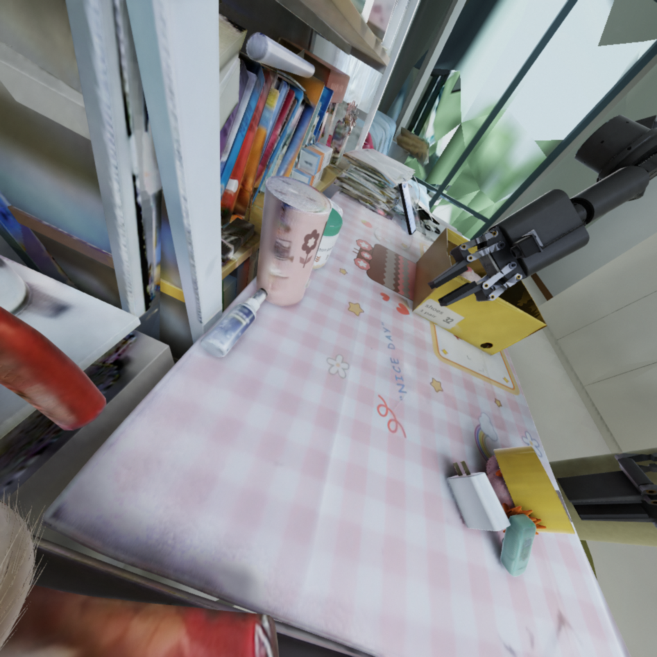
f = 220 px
I need to know: is the yellow tape roll seen at (515, 464) over 60cm from the camera? Yes or no?

no

I need to know: is the shelf book seen at (299, 95) over 90cm from the camera? Yes or no?

no

I need to know: is the red rod seen at (57, 396) over 30cm from the camera? Yes or no?

no

I need to know: is the pink cylinder seen at (289, 237) over 55cm from the camera? Yes or no?

no

I need to know: is the surface at (369, 188) over 46cm from the camera? Yes or no?

yes

I need to know: is the mint green block seen at (514, 562) over 20cm from the camera? Yes or no?

yes

Can you tell how far the surface at (472, 333) is from the camera? Measure in centimeters. Reply in plain English.

The surface at (472, 333) sits about 48.5cm away.

